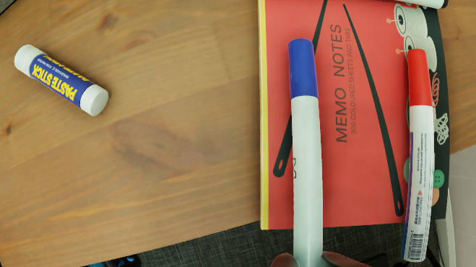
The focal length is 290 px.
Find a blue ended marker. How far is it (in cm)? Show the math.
Pixel: (310, 242)
Edge pixels: (293, 191), (322, 190)
Span in pixels = sqrt((322 - 293)^2 + (191 - 190)^2) = 29 px
True span: about 1.4 cm
Distance = focal length * true span / span in pixels = 290 * 1.4 / 29 = 14.0 cm
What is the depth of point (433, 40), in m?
0.152
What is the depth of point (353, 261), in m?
0.121
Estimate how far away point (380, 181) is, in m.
0.163
